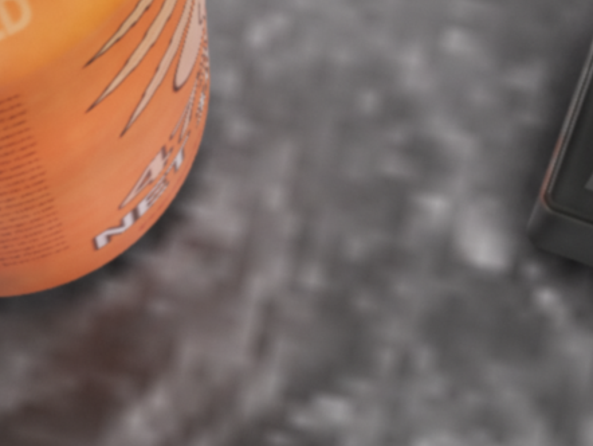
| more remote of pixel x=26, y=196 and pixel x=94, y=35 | pixel x=26, y=196 |
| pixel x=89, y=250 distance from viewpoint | 473 millimetres |
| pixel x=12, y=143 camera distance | 389 millimetres |
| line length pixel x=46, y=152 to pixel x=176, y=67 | 30 millimetres |
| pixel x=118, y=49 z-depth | 379 millimetres |
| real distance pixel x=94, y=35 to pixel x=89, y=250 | 112 millimetres |
